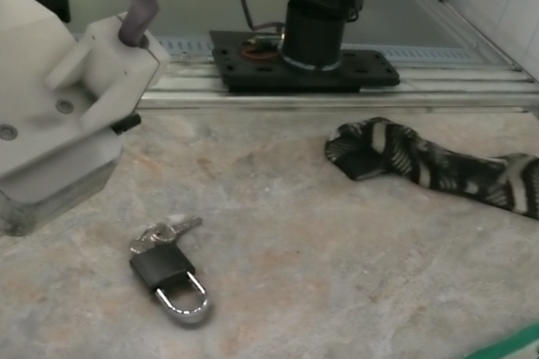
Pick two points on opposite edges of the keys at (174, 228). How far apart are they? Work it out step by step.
Physical size ≈ 5.7 cm
Edge pixels: (128, 245), (202, 219)
Apparent size = sqrt((202 - 128)^2 + (245 - 219)^2) = 78 px
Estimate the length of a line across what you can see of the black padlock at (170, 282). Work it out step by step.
Physical size ≈ 3.0 cm
Edge pixels: (156, 293), (194, 266)
Apparent size = sqrt((194 - 156)^2 + (293 - 266)^2) = 47 px
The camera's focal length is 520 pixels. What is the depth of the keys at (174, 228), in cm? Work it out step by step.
Depth = focal length * physical size / apparent size = 520 * 5.7 / 78 = 38.0 cm
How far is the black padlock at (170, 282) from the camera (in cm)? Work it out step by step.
Depth = focal length * physical size / apparent size = 520 * 3.0 / 47 = 33.2 cm
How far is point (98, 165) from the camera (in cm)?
16.9
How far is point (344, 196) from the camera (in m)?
0.442
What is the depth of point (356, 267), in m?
0.384
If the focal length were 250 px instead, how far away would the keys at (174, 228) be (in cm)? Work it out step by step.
Depth = focal length * physical size / apparent size = 250 * 5.7 / 78 = 18.3 cm
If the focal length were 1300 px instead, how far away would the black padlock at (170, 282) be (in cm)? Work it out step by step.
Depth = focal length * physical size / apparent size = 1300 * 3.0 / 47 = 83.0 cm
